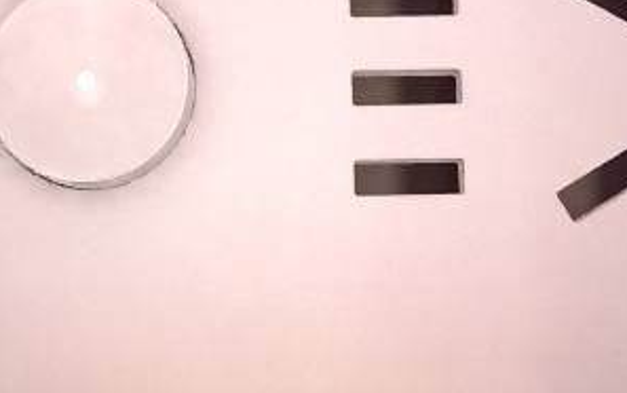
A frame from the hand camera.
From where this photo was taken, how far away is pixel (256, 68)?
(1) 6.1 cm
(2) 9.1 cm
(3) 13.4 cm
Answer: (2) 9.1 cm
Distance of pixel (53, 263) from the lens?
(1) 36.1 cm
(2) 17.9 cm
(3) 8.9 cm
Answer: (3) 8.9 cm
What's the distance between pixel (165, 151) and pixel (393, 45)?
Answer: 1.8 cm
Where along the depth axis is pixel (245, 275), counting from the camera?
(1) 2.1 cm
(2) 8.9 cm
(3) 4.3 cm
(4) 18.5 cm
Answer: (2) 8.9 cm
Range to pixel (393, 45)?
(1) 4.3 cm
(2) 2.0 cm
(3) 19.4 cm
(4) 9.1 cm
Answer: (4) 9.1 cm
